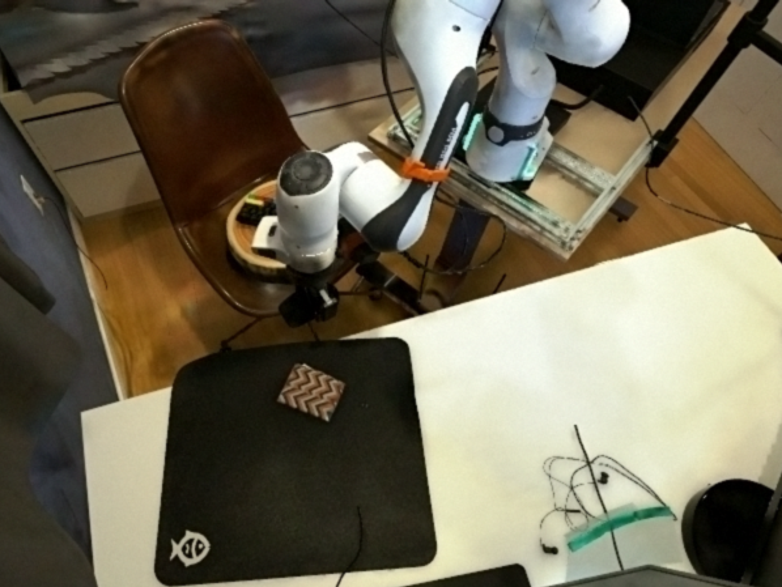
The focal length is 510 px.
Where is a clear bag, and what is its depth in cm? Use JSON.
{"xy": [658, 536], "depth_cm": 83.8}
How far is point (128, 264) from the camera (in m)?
1.937
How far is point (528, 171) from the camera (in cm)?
114.3
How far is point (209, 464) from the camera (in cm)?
87.2
